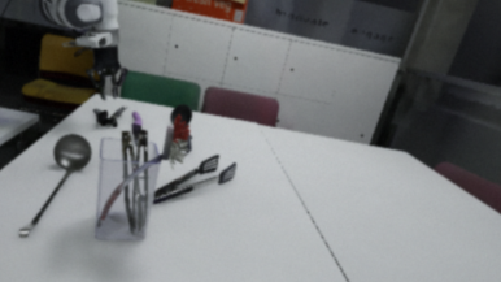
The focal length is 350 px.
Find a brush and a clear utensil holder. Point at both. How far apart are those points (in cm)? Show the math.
Brush: at (182, 137), depth ≈ 59.0 cm
Clear utensil holder: at (107, 216), depth ≈ 62.7 cm
Difference in the image plane ≈ 19.6 cm
Depth difference = 62.7 − 59.0 = 3.7 cm
Distance = √(difference in the image plane² + depth difference²) = √(19.6² + 3.7²) = 19.9 cm
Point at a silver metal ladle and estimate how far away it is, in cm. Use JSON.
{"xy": [68, 156], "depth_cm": 89.4}
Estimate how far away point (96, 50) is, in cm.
106.5
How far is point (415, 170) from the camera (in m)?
1.467
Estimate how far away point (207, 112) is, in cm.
213.1
